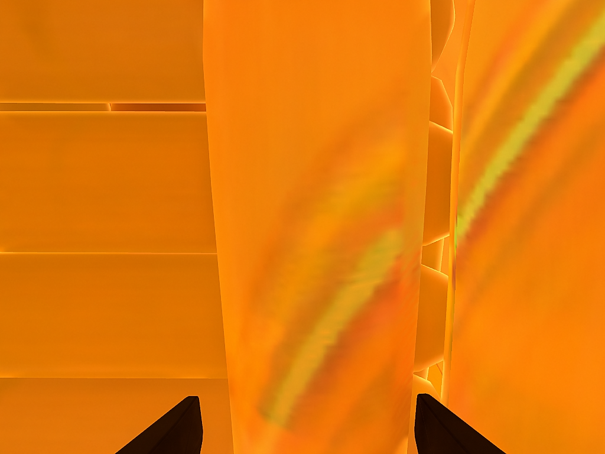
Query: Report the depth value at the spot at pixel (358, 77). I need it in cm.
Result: I'd say 6.7 centimetres.
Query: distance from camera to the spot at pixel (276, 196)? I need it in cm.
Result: Approximately 7.4 centimetres.
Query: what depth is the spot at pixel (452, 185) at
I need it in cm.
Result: The camera is 10.4 centimetres from the spot at pixel (452, 185).
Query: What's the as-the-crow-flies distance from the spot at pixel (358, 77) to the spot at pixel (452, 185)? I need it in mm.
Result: About 49 millimetres apart.
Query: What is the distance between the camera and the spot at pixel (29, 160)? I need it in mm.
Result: I'd say 123 millimetres.
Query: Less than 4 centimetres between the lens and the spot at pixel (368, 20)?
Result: No
